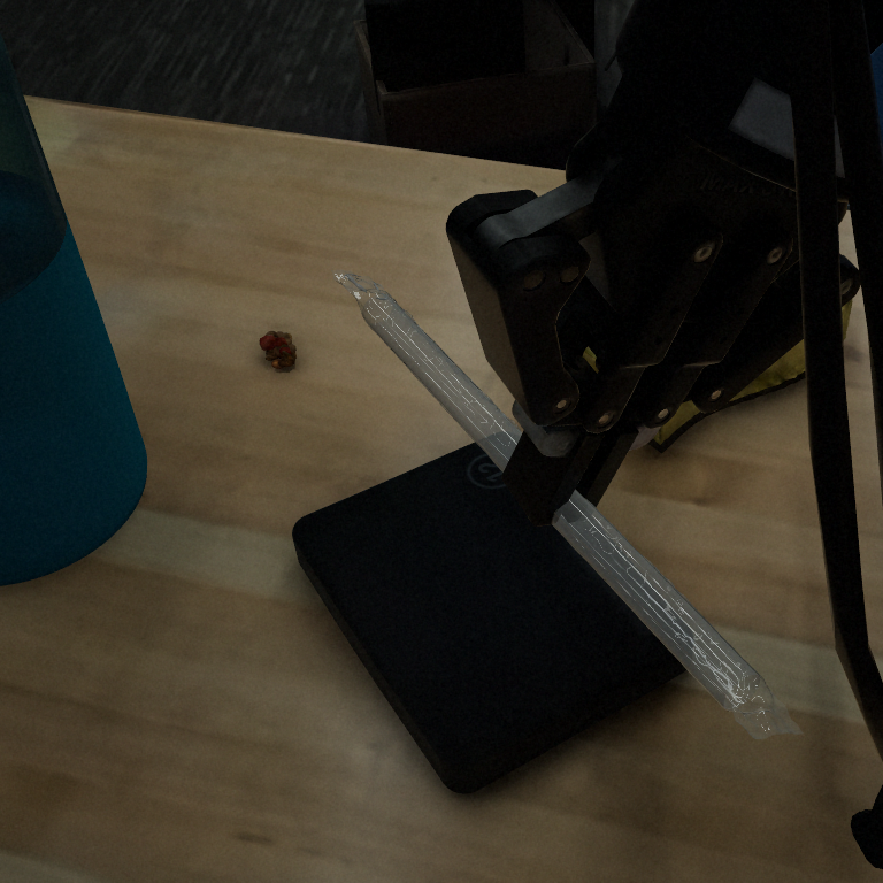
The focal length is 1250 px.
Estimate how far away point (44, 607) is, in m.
0.426
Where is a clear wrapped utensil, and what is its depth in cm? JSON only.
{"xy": [614, 547], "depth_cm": 34.3}
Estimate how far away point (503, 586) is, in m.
0.408
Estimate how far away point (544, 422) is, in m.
0.317
